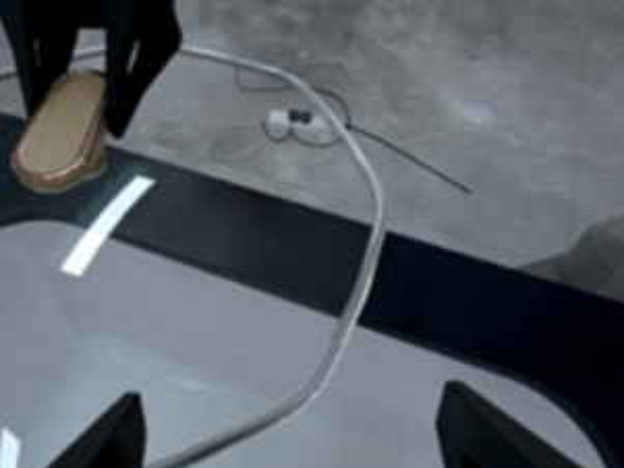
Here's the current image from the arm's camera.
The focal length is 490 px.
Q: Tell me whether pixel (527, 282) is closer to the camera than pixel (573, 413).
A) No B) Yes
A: A
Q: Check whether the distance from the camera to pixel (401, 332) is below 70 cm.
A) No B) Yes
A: B
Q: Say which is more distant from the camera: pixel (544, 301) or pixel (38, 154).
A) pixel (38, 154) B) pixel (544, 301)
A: B
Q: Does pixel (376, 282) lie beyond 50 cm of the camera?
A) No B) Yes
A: A
